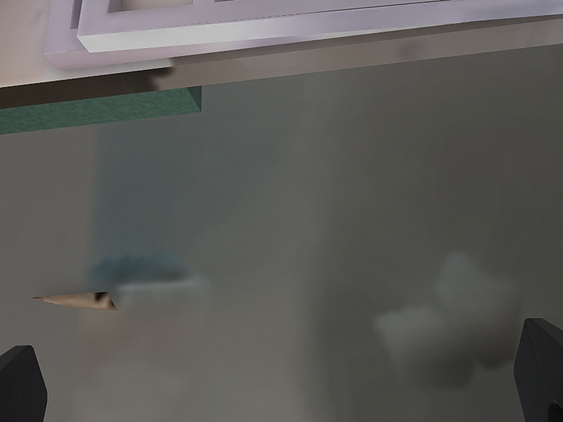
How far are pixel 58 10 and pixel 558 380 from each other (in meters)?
0.294

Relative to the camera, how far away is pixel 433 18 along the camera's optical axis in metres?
0.267

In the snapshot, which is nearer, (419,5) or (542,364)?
(542,364)

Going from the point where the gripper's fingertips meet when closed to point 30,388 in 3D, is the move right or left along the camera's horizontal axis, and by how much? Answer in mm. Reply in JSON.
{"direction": "left", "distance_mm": 44}

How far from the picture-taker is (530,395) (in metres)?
0.109

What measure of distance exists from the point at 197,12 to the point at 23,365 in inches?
8.08

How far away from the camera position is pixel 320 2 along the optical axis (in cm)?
26.8

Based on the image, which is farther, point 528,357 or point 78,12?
point 78,12

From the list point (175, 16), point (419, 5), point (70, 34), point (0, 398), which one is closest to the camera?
point (0, 398)

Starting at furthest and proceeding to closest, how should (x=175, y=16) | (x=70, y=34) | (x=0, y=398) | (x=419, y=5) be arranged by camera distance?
(x=70, y=34), (x=175, y=16), (x=419, y=5), (x=0, y=398)

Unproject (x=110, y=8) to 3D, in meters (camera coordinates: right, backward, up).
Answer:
(-0.080, -0.291, 0.094)

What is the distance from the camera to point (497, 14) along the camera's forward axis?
26.4cm

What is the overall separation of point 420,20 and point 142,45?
0.128 m

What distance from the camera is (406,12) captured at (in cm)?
26.4

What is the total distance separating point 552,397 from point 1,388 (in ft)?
0.291

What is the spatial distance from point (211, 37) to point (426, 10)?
9.6 centimetres

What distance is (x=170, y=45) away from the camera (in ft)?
0.958

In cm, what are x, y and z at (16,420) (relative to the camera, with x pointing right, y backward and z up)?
(-4.5, -10.6, -3.6)

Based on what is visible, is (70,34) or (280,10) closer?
(280,10)

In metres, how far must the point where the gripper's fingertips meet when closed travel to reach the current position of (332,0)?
0.192

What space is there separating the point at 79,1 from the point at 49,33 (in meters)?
0.024

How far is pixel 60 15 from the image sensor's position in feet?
1.020

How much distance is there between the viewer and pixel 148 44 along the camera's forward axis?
292mm

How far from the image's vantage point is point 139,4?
30.3 cm

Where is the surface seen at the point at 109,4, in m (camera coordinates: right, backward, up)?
(-0.080, -0.291, 0.096)

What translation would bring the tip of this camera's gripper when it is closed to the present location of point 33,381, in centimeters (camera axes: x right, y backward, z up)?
(-4.4, 0.3, -0.4)
